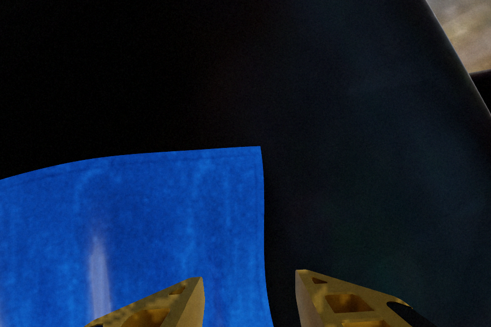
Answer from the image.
distance, fingertips to the surface at (190, 96) - 4.1 inches
sideways alignment to the surface at (34, 70) - 5.0 inches to the left
the surface at (245, 113) separation from fingertips - 3.5 inches
the surface at (34, 70) depth from viewpoint - 4.7 inches
